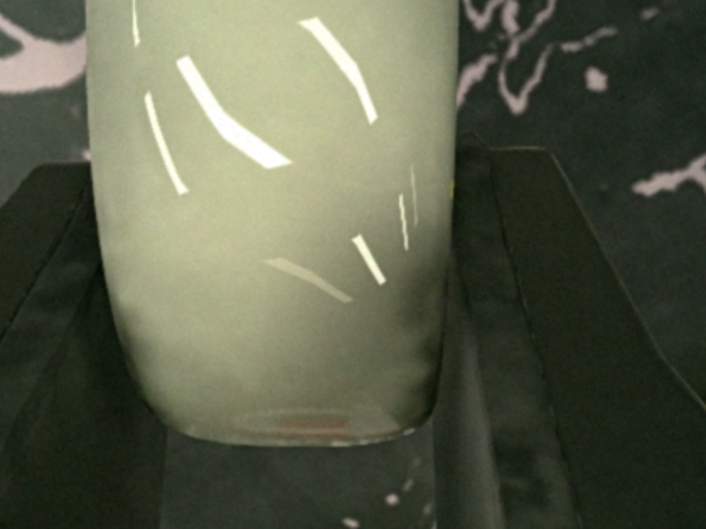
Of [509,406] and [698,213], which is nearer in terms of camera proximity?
[509,406]

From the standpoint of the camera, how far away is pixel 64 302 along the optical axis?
0.205 feet

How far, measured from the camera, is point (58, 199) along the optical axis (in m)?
0.071

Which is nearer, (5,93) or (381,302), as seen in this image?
(381,302)

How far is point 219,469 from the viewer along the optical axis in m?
0.202

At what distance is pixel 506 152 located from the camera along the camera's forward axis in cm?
7.5

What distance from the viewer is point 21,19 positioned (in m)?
0.180

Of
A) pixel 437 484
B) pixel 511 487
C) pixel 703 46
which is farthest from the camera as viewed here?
pixel 703 46

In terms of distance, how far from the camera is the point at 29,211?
7.0 cm

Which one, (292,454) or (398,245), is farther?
(292,454)

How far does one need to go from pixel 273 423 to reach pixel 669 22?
0.427 ft

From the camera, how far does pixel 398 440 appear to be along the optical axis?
20.1 centimetres

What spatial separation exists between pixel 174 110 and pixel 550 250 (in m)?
0.021

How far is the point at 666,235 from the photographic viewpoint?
191 millimetres

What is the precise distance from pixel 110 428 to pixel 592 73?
0.129 m

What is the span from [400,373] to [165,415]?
1.3 centimetres

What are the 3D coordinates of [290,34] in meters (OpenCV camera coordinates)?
(-0.003, -0.010, 0.056)

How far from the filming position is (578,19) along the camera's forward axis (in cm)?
18.1

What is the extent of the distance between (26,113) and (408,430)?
12.7cm

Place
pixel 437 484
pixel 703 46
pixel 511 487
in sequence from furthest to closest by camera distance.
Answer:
pixel 703 46
pixel 437 484
pixel 511 487

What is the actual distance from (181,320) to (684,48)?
0.449 feet

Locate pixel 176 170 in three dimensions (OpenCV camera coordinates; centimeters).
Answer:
(-0.8, -0.4, 5.8)

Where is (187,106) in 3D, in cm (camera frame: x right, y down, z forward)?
(-0.7, -0.7, 5.7)
